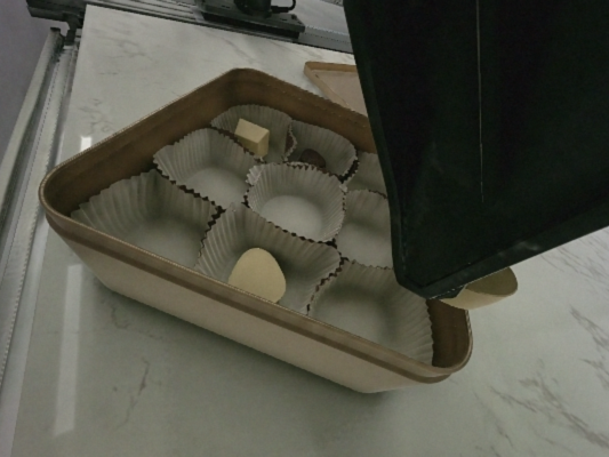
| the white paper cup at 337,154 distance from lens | 0.23 m |
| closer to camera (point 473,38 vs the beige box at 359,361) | point 473,38 |
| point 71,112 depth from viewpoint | 0.19 m |
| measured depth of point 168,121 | 0.15 m |
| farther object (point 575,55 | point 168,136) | point 168,136 |
